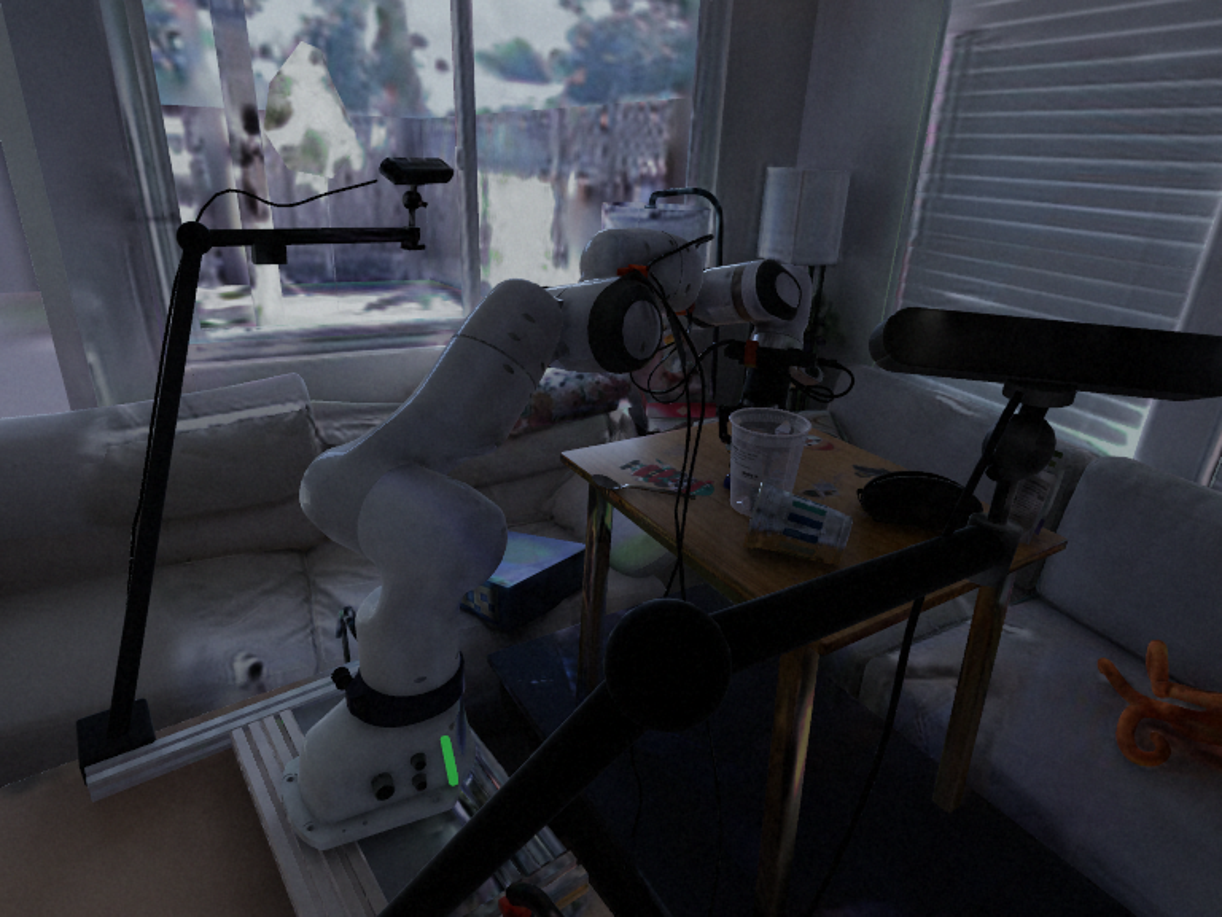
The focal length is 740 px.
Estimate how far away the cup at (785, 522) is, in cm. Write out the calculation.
Actual span ~ 12.3 cm
Edge pixels: (752, 513), (847, 541)
Span in the image = sqrt((847 - 752)**2 + (541 - 513)**2) = 99 px
Distance = focal length * actual span / span in the image = 740 * 12.3 / 99 = 91.9 cm
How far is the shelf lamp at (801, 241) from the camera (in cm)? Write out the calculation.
Actual span ~ 29.7 cm
Edge pixels: (759, 236), (839, 246)
Span in the image = sqrt((839 - 759)**2 + (246 - 236)**2) = 81 px
Distance = focal length * actual span / span in the image = 740 * 29.7 / 81 = 271.3 cm
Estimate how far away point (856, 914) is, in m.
1.092
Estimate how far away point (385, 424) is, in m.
0.772
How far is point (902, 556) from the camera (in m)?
0.356
